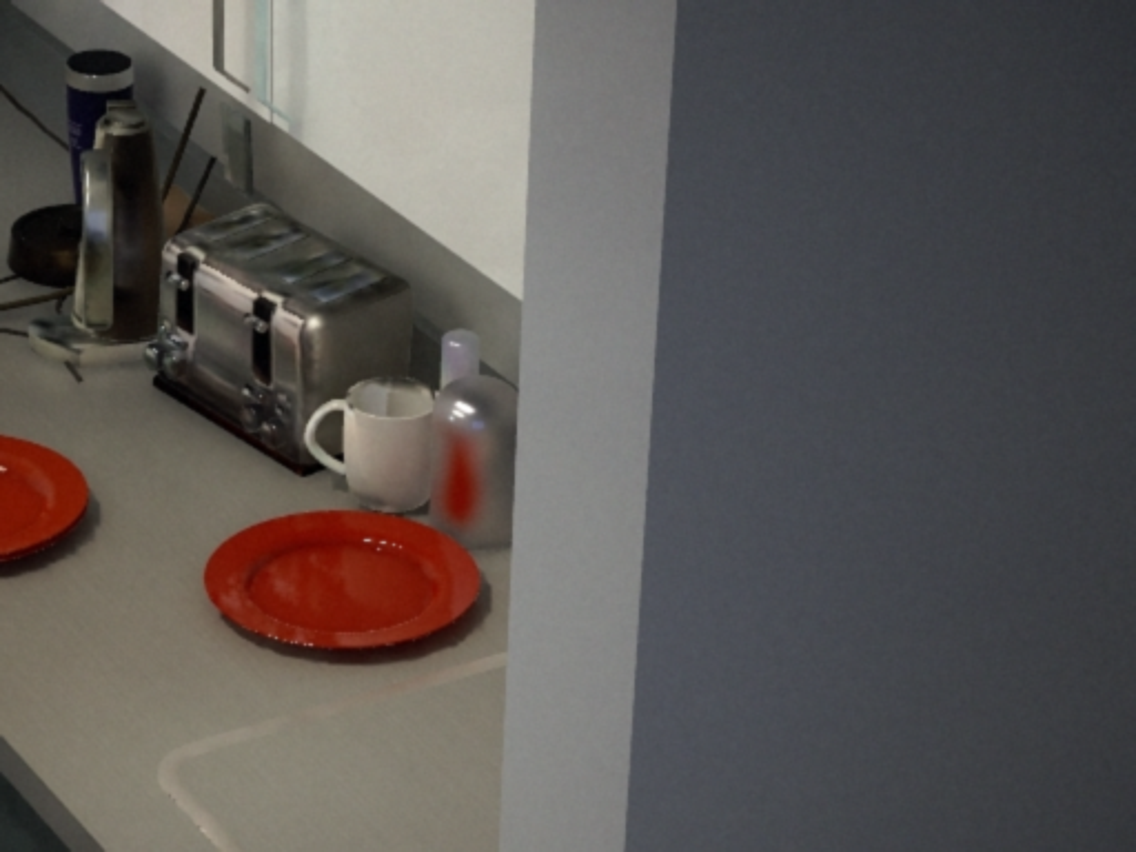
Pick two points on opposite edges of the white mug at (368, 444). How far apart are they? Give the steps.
True size ≈ 12.8 cm
Opposite edges: (363, 503), (374, 377)
Size in the image = sqrt((374 - 363)^2 + (503 - 377)^2) = 126 px
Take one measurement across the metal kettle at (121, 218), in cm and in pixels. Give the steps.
True size ≈ 25.9 cm
Opposite edges: (115, 341), (128, 99)
Size in the image = sqrt((128 - 115)^2 + (341 - 99)^2) = 242 px
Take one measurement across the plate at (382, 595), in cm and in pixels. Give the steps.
True size ≈ 26.1 cm
Opposite edges: (204, 579), (478, 579)
Size in the image = 478 - 204 = 274 px
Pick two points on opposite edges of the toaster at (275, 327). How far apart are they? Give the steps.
True size ≈ 22.9 cm
Opposite edges: (217, 425), (330, 237)
Size in the image = sqrt((330 - 217)^2 + (425 - 237)^2) = 219 px
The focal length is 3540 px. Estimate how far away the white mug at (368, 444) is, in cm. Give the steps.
Depth = focal length * true size / size in the image = 3540 * 12.8 / 126 = 359.6 cm
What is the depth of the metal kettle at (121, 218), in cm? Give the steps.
Depth = focal length * true size / size in the image = 3540 * 25.9 / 242 = 378.9 cm
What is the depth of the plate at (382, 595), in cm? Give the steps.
Depth = focal length * true size / size in the image = 3540 * 26.1 / 274 = 337.2 cm
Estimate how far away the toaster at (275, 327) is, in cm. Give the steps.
Depth = focal length * true size / size in the image = 3540 * 22.9 / 219 = 370.2 cm
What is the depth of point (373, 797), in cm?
307.8
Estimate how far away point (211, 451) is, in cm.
363.7
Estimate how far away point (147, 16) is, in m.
3.306
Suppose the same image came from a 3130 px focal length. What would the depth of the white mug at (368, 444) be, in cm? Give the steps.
Depth = focal length * true size / size in the image = 3130 * 12.8 / 126 = 318.0 cm
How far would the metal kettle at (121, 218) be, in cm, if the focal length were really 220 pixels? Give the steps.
Depth = focal length * true size / size in the image = 220 * 25.9 / 242 = 23.5 cm
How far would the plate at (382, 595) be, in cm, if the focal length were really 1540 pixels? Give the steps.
Depth = focal length * true size / size in the image = 1540 * 26.1 / 274 = 146.7 cm
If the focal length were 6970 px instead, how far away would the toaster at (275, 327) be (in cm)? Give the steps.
Depth = focal length * true size / size in the image = 6970 * 22.9 / 219 = 728.8 cm
